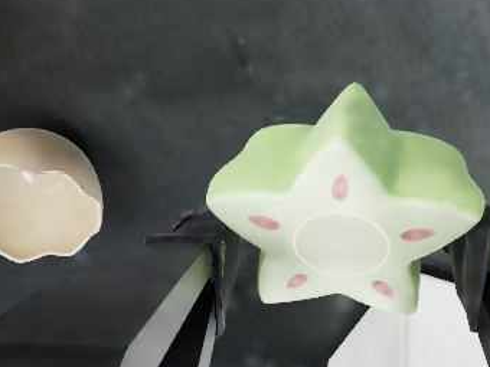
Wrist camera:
How far should the hand move laterally to line up with the egg shell seen at (19, 196)? I need it in centimetres.

10.0 centimetres to the left

Looking down the gripper's axis, how far ahead of the tips is the egg shell seen at (19, 196)? I need it in centimetres.

5.2 centimetres

